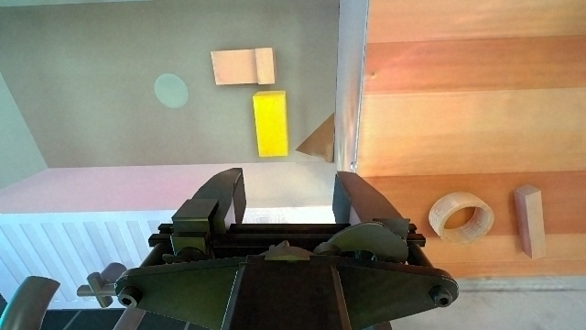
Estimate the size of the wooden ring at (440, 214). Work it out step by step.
Actual size ~ 4.3 cm
Edges: (440, 198), (481, 238)
Apparent size = sqrt((481 - 440)**2 + (238 - 198)**2) = 57 px
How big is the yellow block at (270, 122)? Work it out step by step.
Actual size ~ 6.2 cm
Edges: (268, 90), (272, 155)
Apparent size = sqrt((272 - 268)**2 + (155 - 90)**2) = 65 px
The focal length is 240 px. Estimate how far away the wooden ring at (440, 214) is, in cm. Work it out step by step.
Depth = focal length * actual size / apparent size = 240 * 4.3 / 57 = 18.1 cm
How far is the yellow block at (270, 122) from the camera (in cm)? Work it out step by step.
Depth = focal length * actual size / apparent size = 240 * 6.2 / 65 = 22.9 cm
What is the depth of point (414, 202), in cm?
18.9
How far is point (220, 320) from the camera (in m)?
0.075
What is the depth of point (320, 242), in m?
0.085
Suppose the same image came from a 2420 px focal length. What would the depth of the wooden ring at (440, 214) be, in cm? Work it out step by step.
Depth = focal length * actual size / apparent size = 2420 * 4.3 / 57 = 182.6 cm
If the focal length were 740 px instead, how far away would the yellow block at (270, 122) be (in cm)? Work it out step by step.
Depth = focal length * actual size / apparent size = 740 * 6.2 / 65 = 70.6 cm
